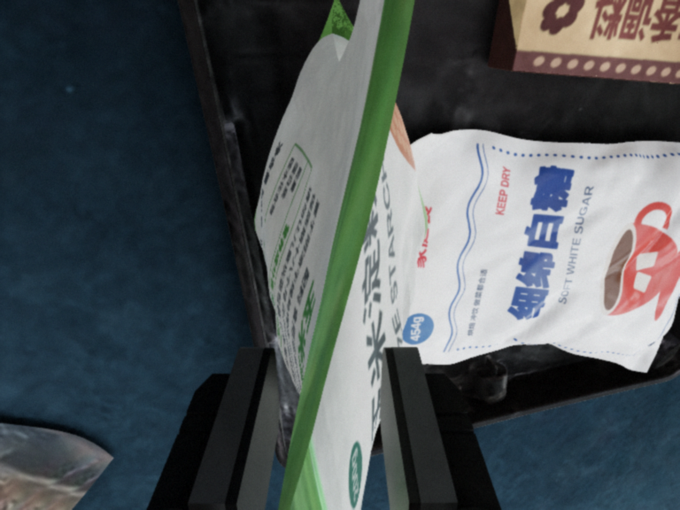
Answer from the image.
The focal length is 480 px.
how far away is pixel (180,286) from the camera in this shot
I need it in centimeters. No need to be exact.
About 25 cm.

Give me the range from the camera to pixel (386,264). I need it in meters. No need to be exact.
Maybe 0.14 m.

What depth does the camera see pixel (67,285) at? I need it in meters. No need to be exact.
Close to 0.24 m.

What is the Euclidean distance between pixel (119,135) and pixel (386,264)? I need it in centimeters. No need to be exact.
~15 cm

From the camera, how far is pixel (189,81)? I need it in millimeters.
Around 211 mm.

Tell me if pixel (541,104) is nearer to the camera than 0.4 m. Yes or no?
yes

